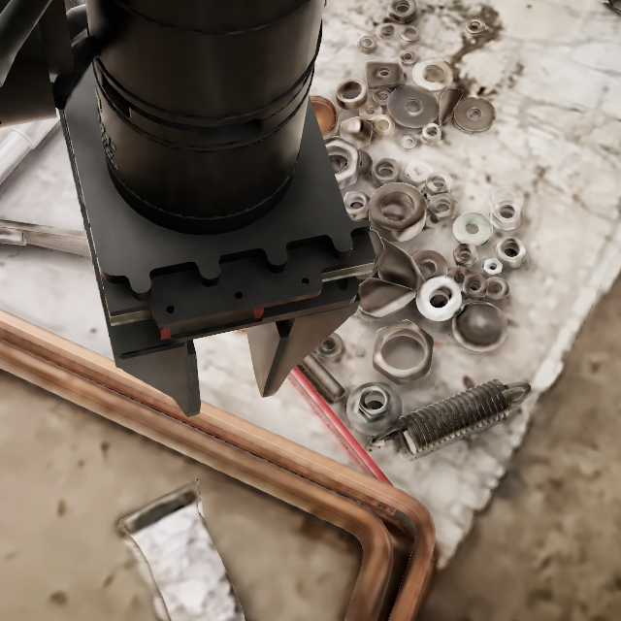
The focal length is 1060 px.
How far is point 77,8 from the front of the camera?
0.921ft

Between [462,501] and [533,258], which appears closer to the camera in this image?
[462,501]

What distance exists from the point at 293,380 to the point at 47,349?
4.27 inches

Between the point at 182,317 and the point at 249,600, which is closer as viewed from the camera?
the point at 182,317

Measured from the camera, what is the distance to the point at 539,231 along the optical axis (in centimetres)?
48.5

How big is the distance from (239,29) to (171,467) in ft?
0.845

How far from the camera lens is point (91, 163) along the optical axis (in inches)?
12.31

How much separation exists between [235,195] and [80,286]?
21.2 cm

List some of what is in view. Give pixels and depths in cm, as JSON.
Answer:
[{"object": "crumpled tube", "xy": [189, 580], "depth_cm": 41.6}, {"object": "copper-coloured hex key", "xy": [265, 480], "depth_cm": 42.8}, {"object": "large hex key", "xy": [397, 614], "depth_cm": 40.6}, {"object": "big nut", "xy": [427, 342], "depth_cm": 45.4}, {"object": "dark coil spring", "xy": [471, 405], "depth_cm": 43.1}]

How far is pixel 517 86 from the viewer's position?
0.521 meters

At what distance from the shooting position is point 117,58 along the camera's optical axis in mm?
244

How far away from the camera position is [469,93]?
1.708ft

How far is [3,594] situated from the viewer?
425mm

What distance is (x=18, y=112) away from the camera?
0.229 metres

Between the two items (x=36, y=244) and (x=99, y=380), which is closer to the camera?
(x=99, y=380)

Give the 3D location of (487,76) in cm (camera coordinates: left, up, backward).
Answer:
(-8.7, 11.6, -52.5)

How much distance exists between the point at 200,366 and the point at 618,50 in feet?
0.855

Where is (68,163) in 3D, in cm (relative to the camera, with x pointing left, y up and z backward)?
(11.7, 7.1, -51.3)
